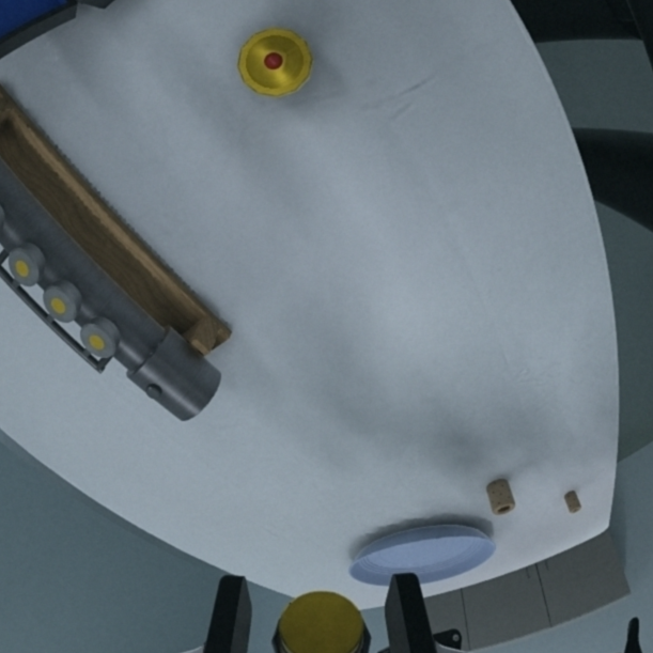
how far do I still have to push forward to be even with the yellow cap at x=289, y=60 -> 3.5 inches
how far do I still have to push forward to be even with the cork at x=499, y=491 -> 7.7 inches
how far do I still have to push forward to be even with pixel x=259, y=164 -> 5.1 inches
how far do I still have to push forward to be even with pixel x=219, y=298 -> 6.1 inches
How much should the hand move in the plane at right angles to the fingers to point right at the yellow cap at x=289, y=60? -> 0.4 inches to the left, 6.3 inches up
